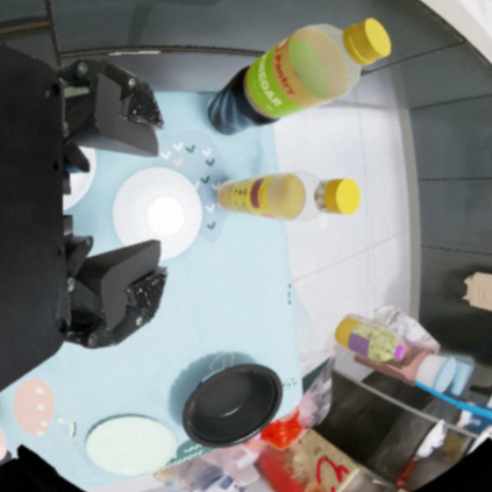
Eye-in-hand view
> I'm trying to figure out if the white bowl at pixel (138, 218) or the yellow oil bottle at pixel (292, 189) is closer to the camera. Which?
The yellow oil bottle
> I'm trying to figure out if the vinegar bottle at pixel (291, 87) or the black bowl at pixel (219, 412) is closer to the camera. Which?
The vinegar bottle
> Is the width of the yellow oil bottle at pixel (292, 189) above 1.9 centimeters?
Yes
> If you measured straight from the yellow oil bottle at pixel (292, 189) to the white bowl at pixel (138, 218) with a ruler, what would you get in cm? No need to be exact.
16 centimeters
